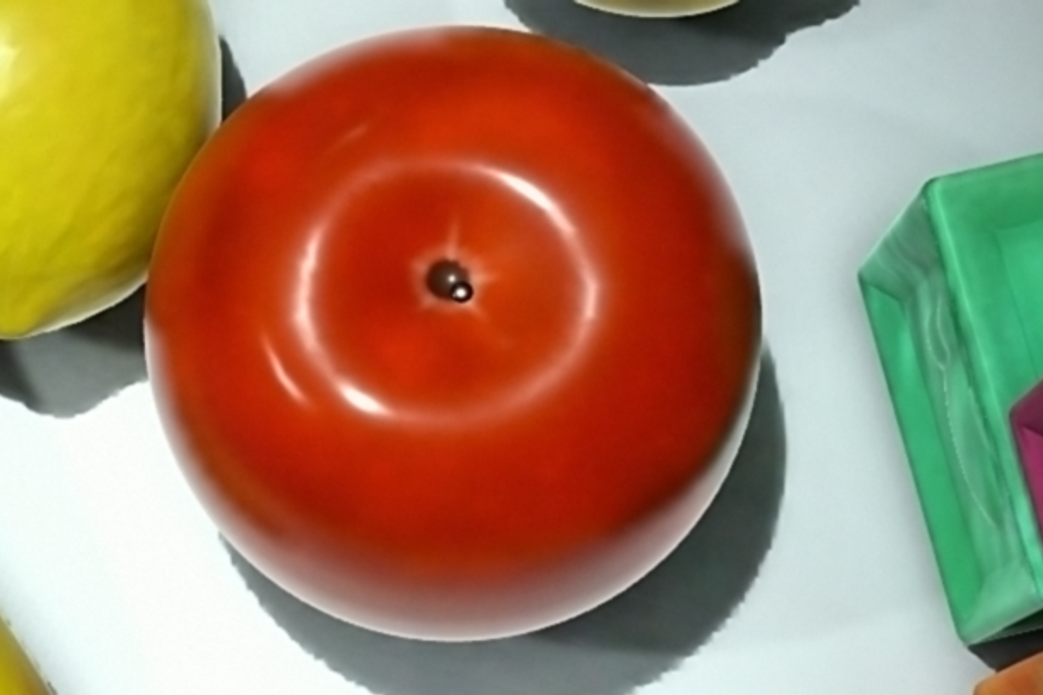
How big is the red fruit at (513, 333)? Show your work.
Physical size ≈ 7.3 cm
Edge pixels: (144, 333), (761, 333)
Apparent size = 761 - 144 = 617 px
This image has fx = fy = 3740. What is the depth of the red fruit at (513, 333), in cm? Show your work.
Depth = focal length * physical size / apparent size = 3740 * 7.3 / 617 = 44.2 cm
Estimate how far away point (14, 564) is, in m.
0.495
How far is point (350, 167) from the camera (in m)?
0.432
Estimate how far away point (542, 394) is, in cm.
42.7
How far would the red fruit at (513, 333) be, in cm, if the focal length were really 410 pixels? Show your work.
Depth = focal length * physical size / apparent size = 410 * 7.3 / 617 = 4.9 cm
